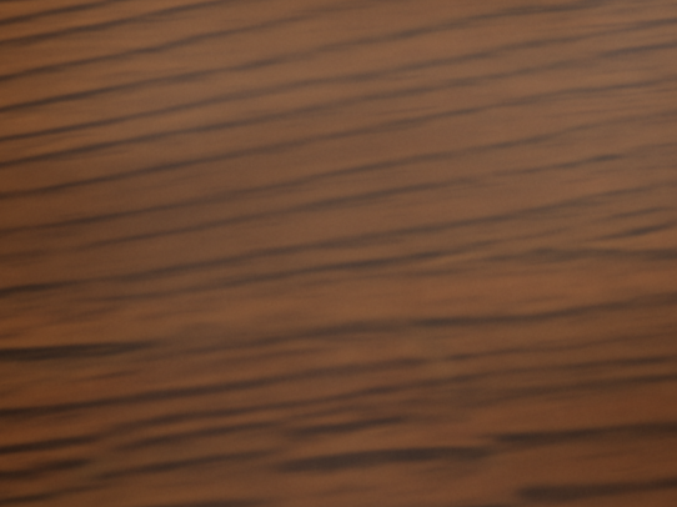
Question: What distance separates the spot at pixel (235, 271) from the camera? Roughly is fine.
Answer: 0.19 m

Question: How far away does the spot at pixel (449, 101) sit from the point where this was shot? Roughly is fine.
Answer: 0.22 m

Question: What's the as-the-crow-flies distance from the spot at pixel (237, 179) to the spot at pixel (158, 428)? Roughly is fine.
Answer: 0.05 m

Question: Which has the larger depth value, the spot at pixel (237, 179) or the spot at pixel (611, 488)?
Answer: The spot at pixel (237, 179)

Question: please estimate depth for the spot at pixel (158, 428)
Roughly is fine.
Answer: 0.17 m

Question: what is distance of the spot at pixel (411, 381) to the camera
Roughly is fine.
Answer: 0.19 m

